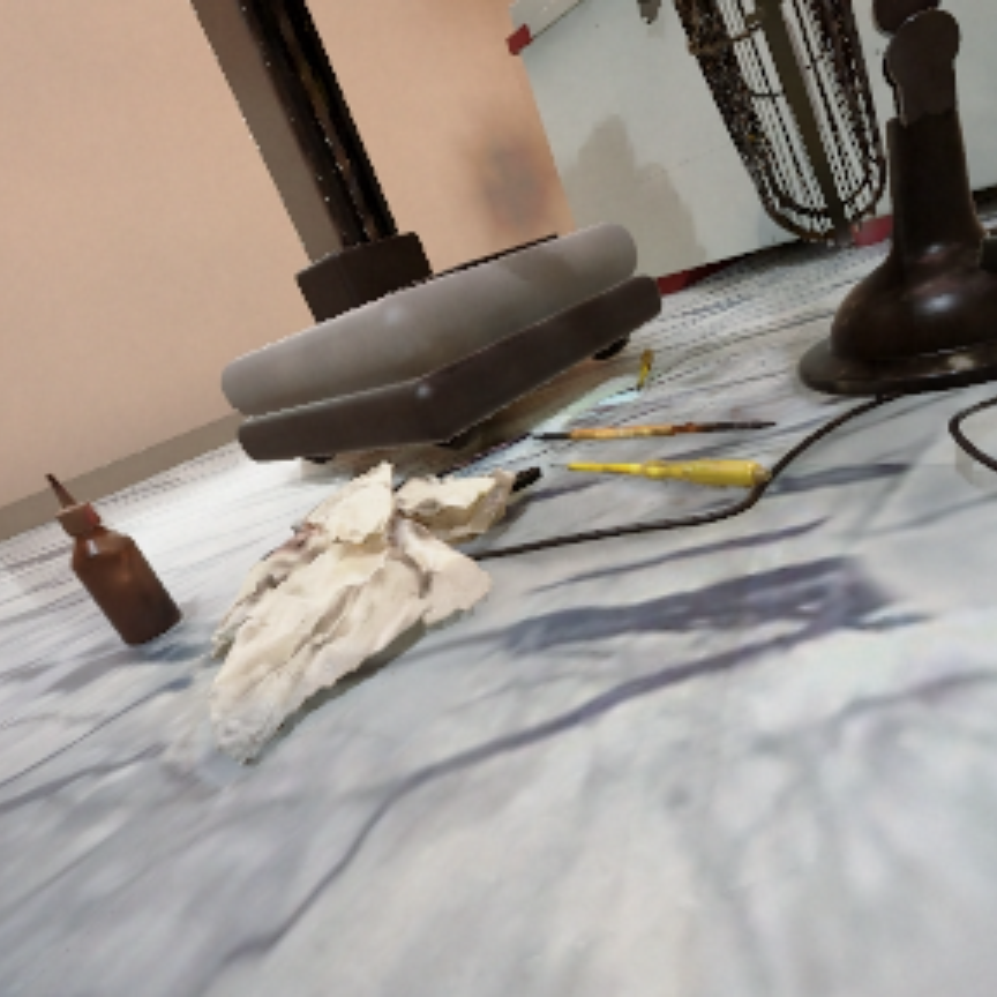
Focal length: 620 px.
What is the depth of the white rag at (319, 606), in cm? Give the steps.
True size ≈ 24.3 cm
Edge pixels: (214, 679), (515, 472)
Apparent size = √((515 - 214)² + (679 - 472)²) = 365 px
Distance = focal length · true size / apparent size = 620 · 24.3 / 365 = 41.3 cm
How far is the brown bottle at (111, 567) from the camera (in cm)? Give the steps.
True size ≈ 9.9 cm
Edge pixels: (86, 531), (157, 636)
Apparent size = √((157 - 86)² + (636 - 531)²) = 127 px
Distance = focal length · true size / apparent size = 620 · 9.9 / 127 = 48.3 cm
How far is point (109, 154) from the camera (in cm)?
158.0
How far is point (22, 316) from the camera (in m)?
1.482
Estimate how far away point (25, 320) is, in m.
1.486
